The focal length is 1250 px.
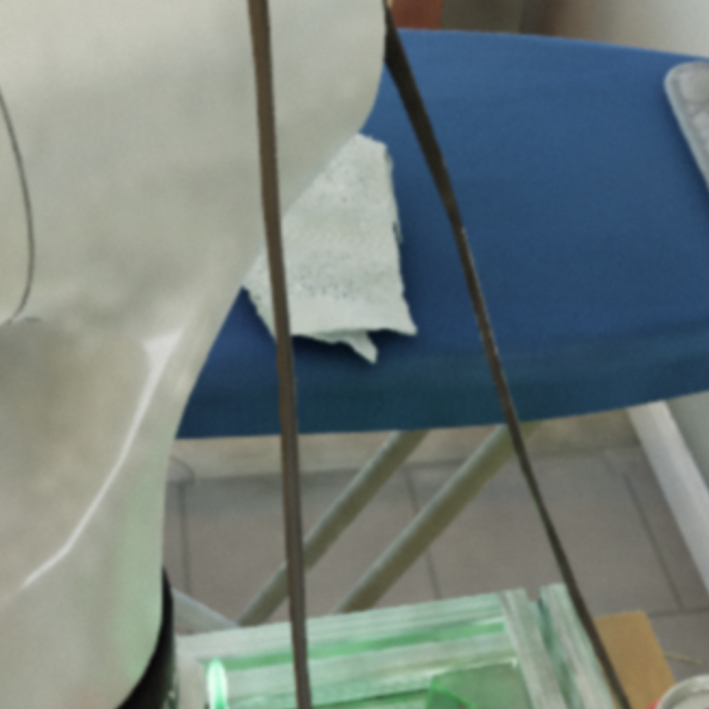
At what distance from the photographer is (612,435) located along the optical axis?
1.886m

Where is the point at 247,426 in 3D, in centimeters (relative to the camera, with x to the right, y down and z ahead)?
(-5.6, 3.8, 66.6)

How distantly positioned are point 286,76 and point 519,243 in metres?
0.446

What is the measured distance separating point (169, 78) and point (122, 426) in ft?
0.316

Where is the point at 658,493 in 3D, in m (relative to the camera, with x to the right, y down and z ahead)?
(0.438, 0.201, 1.804)

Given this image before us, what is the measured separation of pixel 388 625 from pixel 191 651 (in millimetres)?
91

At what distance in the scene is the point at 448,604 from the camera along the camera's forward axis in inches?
23.89

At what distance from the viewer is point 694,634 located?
5.342ft

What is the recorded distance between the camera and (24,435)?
0.329 m

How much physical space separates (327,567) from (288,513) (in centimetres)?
143.9

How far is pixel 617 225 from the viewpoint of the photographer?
2.430 ft

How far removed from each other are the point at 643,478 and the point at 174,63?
1639mm

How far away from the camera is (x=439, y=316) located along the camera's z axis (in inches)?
26.65

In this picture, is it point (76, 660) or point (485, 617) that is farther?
point (485, 617)

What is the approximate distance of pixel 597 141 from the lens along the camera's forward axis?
802mm

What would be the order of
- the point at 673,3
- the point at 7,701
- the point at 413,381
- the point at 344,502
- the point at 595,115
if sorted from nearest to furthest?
1. the point at 7,701
2. the point at 413,381
3. the point at 595,115
4. the point at 344,502
5. the point at 673,3

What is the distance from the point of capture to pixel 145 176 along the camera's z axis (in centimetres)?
27.6

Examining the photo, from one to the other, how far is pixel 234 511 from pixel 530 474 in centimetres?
135.3

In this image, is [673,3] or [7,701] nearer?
[7,701]

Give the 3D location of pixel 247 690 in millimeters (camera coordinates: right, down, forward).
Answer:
(-47, 148, 566)

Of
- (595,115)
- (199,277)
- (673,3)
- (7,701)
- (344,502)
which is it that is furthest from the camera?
(673,3)

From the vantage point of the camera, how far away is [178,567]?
166.0cm

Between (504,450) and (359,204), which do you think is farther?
(504,450)
